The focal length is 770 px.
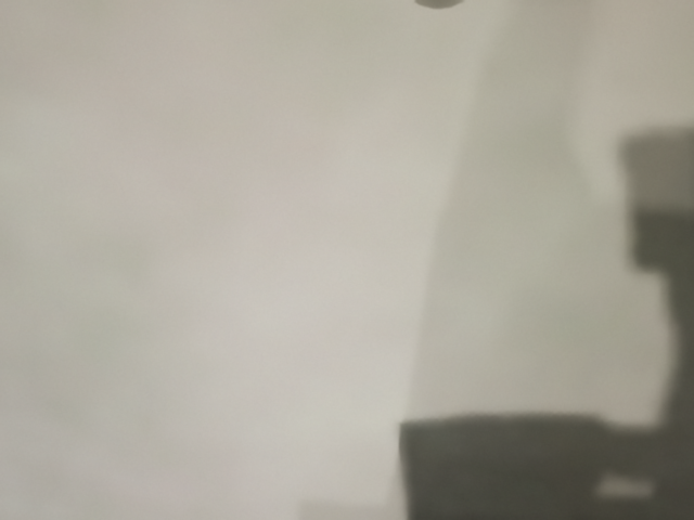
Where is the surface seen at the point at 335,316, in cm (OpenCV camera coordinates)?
(-0.2, 1.2, 16.8)

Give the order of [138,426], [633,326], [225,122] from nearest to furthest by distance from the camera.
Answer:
[225,122] < [633,326] < [138,426]

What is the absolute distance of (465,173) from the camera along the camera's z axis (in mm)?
148

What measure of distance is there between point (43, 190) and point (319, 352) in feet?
0.22

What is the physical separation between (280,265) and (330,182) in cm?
2.2

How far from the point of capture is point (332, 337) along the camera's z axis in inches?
6.74

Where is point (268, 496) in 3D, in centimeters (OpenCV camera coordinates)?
(-2.0, 6.1, 20.1)

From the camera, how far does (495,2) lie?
0.13 meters

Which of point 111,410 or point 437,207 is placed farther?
point 111,410

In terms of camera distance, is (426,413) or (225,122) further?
(426,413)

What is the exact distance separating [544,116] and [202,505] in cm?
13.3

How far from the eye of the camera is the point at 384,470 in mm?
194

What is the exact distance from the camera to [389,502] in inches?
7.87

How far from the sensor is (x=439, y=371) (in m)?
0.17

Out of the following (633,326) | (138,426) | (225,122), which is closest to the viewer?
(225,122)

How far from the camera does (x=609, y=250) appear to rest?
15.6 cm

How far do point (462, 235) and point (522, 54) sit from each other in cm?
3.8

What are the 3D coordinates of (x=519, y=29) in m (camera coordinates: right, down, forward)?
(0.030, -0.040, 0.133)

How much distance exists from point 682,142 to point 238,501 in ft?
0.45

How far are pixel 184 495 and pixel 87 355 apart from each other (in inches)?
1.96

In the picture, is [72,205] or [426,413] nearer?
[72,205]

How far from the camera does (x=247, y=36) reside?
5.33 inches

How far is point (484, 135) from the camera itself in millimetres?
144
